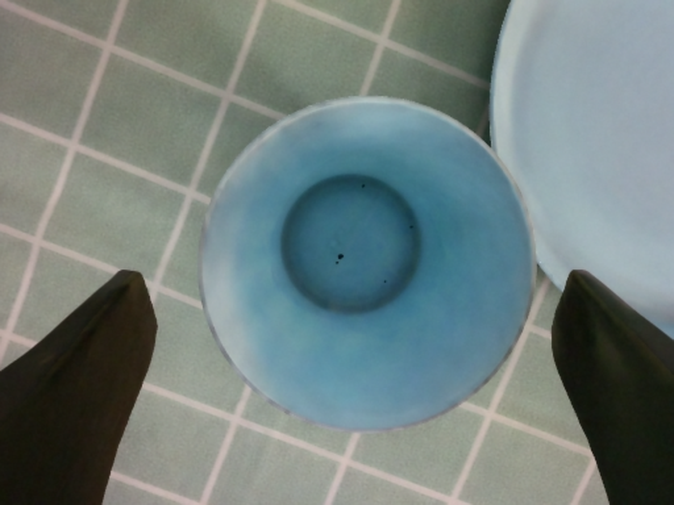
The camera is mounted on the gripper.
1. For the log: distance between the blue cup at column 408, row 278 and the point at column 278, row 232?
around 52 millimetres
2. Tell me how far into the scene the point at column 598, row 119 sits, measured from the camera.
around 186 millimetres
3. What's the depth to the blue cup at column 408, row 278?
around 190 millimetres
